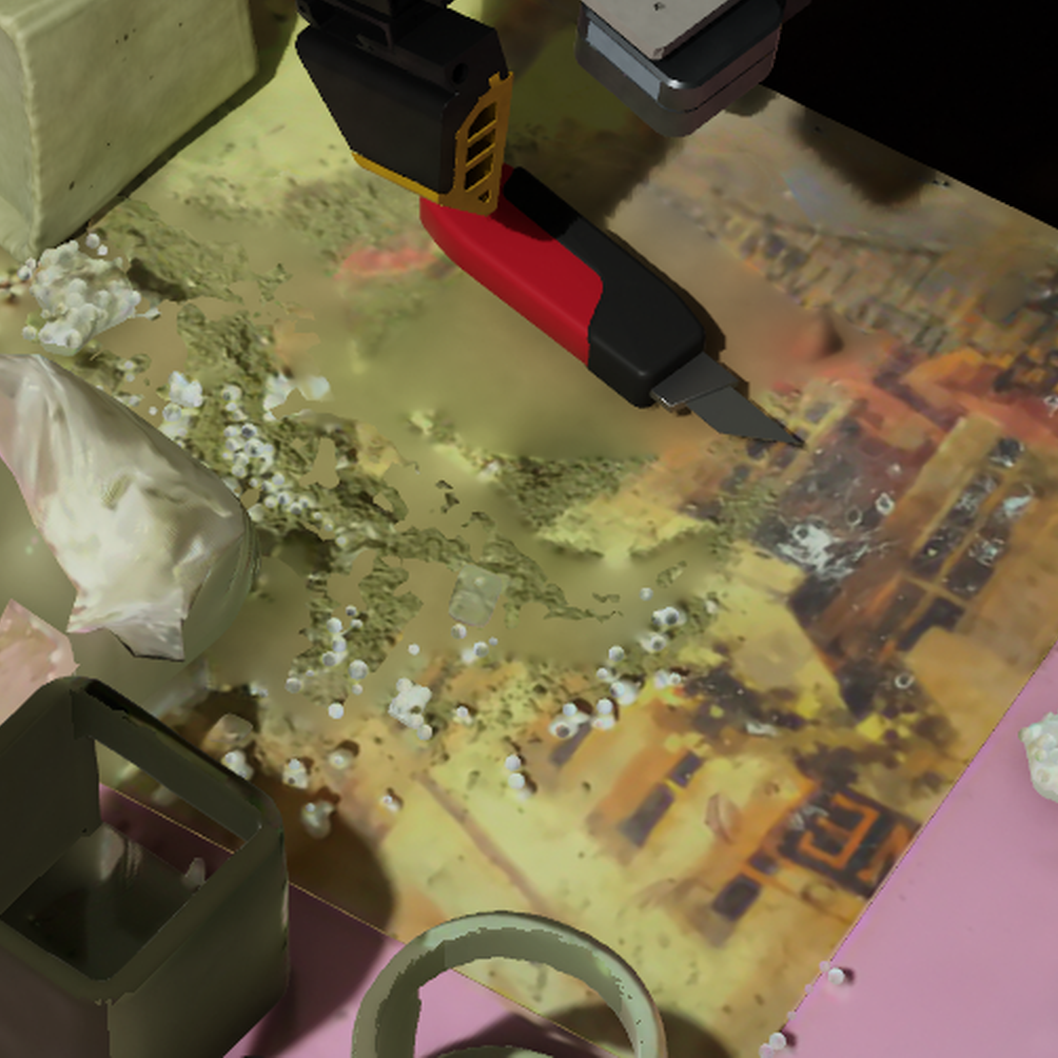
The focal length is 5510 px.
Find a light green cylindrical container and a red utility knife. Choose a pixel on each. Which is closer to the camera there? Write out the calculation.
Light green cylindrical container: pixel (538, 938), depth ≈ 137.2 cm
Red utility knife: pixel (586, 287), depth ≈ 156.8 cm
Compare the depths: 137.2 < 156.8
Closer to the camera: light green cylindrical container
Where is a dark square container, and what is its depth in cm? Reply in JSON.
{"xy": [36, 867], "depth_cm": 145.3}
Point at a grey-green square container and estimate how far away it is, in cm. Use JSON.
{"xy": [45, 32], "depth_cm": 153.4}
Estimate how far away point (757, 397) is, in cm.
156.5
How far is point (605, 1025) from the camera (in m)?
1.44
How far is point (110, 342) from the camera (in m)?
1.57
